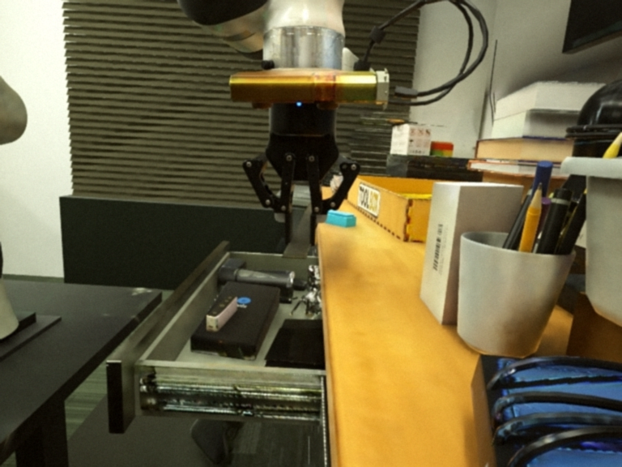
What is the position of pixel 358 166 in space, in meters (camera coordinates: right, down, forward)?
(0.052, -0.074, 0.453)

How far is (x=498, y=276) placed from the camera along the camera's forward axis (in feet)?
0.93

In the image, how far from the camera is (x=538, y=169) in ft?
0.84

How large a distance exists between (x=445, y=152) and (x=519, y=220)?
136.1cm

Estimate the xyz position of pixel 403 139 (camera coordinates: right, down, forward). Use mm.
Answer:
(362, -368, 1601)

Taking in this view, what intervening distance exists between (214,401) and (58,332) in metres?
0.41

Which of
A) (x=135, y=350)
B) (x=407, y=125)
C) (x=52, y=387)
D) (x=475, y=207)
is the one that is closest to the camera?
(x=475, y=207)

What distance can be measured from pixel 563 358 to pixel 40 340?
2.452 feet

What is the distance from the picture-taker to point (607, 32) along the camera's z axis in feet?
3.10

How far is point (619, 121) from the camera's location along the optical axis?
34.7 centimetres

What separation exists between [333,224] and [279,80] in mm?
468

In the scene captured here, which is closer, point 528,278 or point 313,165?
point 528,278

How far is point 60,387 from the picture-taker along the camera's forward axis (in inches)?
21.71

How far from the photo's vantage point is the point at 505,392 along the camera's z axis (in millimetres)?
187

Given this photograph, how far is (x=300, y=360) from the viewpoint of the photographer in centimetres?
55.5

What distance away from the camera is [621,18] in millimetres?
905

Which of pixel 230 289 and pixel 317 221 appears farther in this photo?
pixel 230 289
